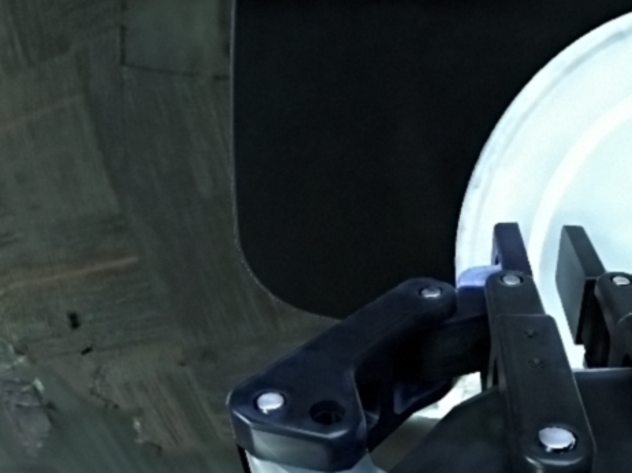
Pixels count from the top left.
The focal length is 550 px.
Q: Depth to the point at (x=328, y=160), please. I need it in centimeters.
A: about 18.2 cm
Q: Which is closer to the camera if you compare the point at (x=631, y=145) and the point at (x=334, y=290)?
A: the point at (x=631, y=145)
Q: what depth is the point at (x=561, y=93) at
I need it in centimeters.
A: about 15.9 cm
Q: Could you tell me how far apart the point at (x=610, y=450) and the point at (x=631, y=145) really are in centimeters?
A: about 11.8 cm
Q: Please tell me the depth of the point at (x=621, y=384) as seen from the camera. I need it in centimeters.
A: about 8.5 cm
Q: Can you tell how far the point at (x=610, y=450) is from the camera in centimeters?
A: about 7.1 cm
Q: What depth would a depth sensor at the camera report for the point at (x=252, y=204) in centimeters?
A: about 19.2 cm
